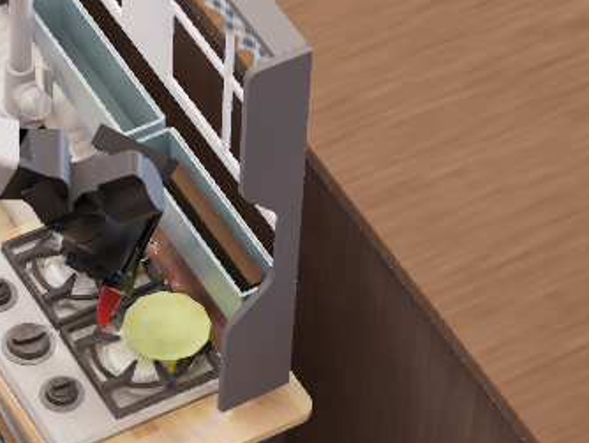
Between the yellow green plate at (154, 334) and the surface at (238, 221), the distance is 0.17 meters.
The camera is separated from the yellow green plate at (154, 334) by 3.74 meters.
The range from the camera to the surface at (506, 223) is 3.73 meters.
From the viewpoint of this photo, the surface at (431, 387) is 3.77 meters away.
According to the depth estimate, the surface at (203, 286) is 3.84 meters from the camera.
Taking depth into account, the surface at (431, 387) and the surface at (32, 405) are 0.44 meters apart.
